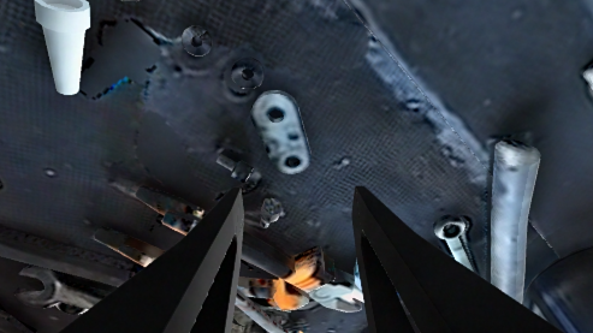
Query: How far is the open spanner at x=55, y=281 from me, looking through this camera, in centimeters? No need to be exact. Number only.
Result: 19
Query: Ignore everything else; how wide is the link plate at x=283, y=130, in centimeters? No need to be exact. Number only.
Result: 2
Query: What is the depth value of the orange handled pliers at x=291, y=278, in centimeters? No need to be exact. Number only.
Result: 19
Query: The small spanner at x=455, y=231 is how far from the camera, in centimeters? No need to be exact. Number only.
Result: 19
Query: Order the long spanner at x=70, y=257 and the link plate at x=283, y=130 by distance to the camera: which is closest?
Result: link plate
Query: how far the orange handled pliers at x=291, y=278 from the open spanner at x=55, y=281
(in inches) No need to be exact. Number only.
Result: 5
